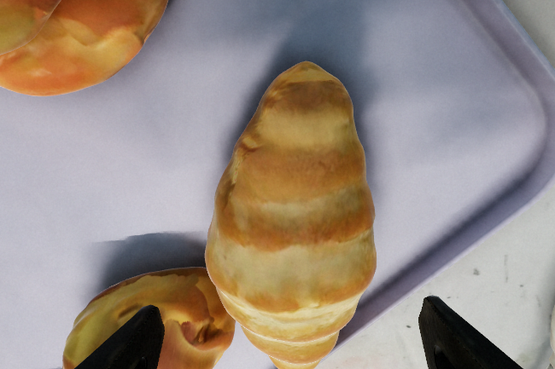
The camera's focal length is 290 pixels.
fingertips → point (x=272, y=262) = 2 cm.
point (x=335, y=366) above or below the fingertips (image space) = Below.
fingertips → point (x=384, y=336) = 10 cm.
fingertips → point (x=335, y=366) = 11 cm.
